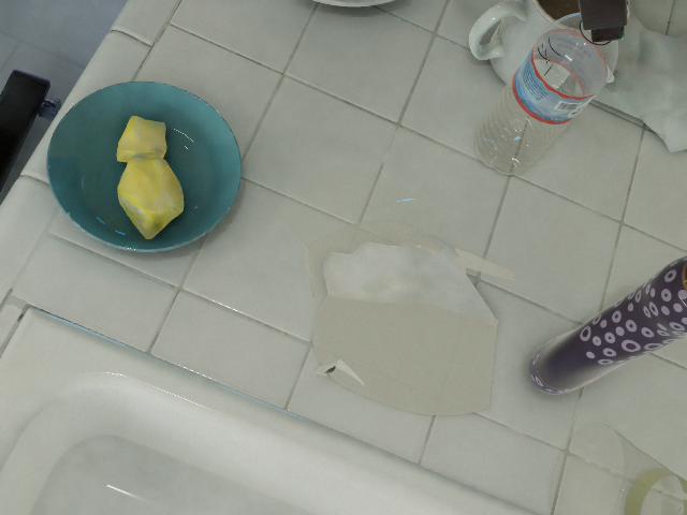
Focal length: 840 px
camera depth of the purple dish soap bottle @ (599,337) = 582 mm.
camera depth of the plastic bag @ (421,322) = 688 mm.
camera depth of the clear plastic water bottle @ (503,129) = 703 mm.
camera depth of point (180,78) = 726 mm.
